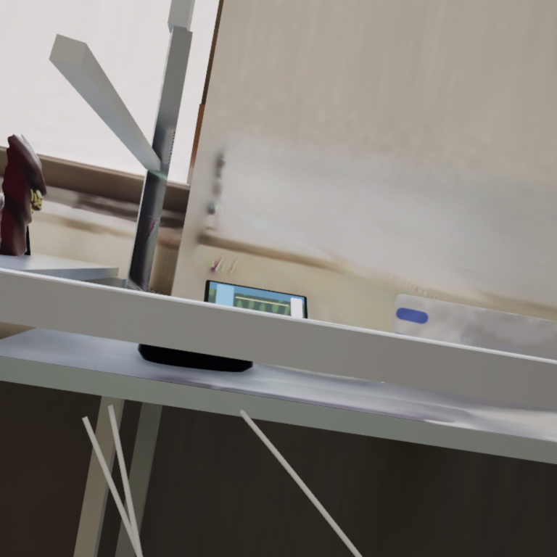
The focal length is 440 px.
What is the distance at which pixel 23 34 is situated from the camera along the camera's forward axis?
80.0cm

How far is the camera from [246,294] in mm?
702

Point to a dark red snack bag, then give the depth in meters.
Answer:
(29, 196), 0.570 meters

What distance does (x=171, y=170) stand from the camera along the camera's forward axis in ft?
2.74

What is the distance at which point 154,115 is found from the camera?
0.83 metres

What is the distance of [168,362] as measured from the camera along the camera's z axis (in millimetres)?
391

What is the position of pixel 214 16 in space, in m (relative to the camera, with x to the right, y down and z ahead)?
(-0.121, -0.493, 0.835)

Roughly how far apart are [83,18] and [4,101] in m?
0.21

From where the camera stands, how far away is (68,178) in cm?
80.1

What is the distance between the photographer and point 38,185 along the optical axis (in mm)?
580

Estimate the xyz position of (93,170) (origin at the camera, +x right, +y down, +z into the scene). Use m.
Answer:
(-0.335, -0.196, 0.804)

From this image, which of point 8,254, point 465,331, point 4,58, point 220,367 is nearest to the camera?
point 220,367

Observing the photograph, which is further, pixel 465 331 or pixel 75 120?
pixel 75 120

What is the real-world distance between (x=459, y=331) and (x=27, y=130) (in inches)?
32.02

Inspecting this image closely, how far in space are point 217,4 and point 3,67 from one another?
0.40 metres

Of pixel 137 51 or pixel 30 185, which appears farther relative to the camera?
pixel 137 51

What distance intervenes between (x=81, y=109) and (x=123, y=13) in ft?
0.63

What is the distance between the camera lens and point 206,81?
827mm
